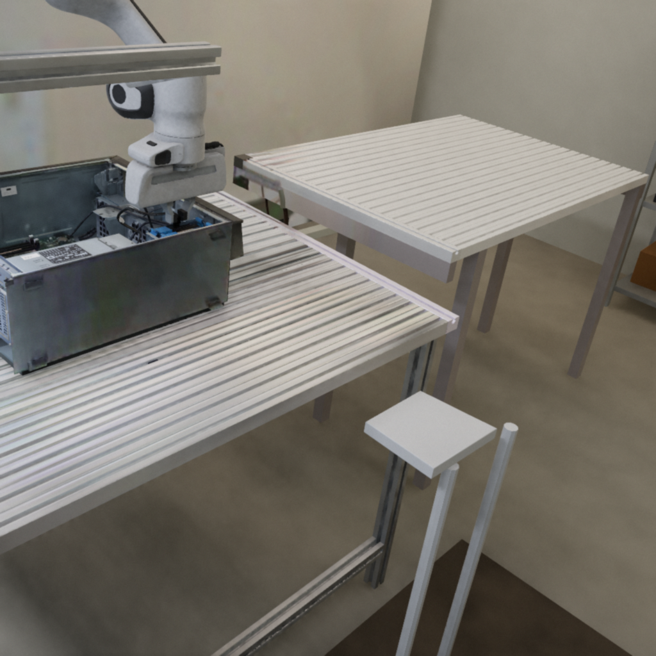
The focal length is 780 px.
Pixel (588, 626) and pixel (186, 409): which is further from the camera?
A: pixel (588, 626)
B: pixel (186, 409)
A
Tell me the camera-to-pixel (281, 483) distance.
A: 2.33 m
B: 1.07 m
A
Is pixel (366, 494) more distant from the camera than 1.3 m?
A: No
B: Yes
B
